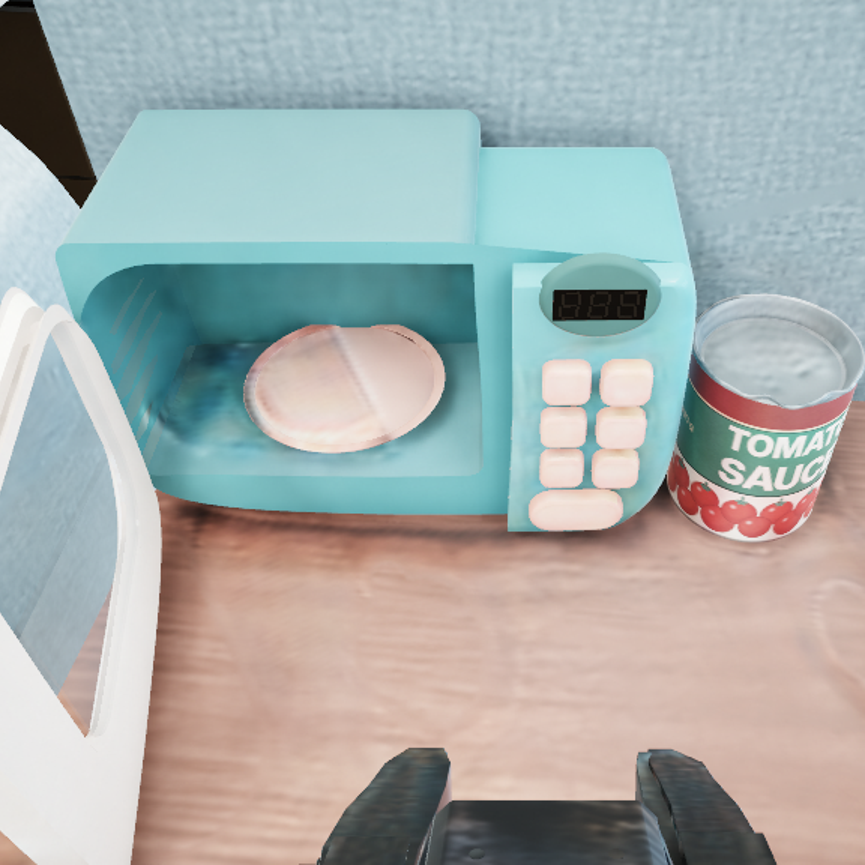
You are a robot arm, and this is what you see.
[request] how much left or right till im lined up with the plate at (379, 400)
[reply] 6.8cm to the left
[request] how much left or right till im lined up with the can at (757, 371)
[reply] 8.6cm to the right
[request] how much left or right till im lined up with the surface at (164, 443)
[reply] 15.8cm to the left
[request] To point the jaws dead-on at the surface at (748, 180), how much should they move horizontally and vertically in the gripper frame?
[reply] 9.0cm to the right / 14.5cm up
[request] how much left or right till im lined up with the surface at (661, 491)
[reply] 5.6cm to the right
